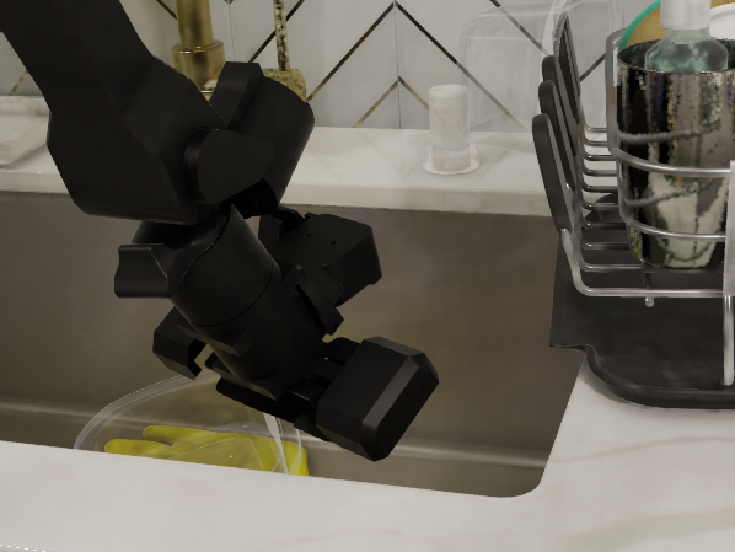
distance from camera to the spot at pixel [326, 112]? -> 44.8 inches.
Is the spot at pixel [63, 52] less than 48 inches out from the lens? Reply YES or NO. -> YES.
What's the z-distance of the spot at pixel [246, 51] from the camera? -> 44.8 inches.
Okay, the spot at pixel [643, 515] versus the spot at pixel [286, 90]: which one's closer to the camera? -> The spot at pixel [643, 515].
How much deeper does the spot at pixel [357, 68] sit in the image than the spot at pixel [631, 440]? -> 19.6 inches.
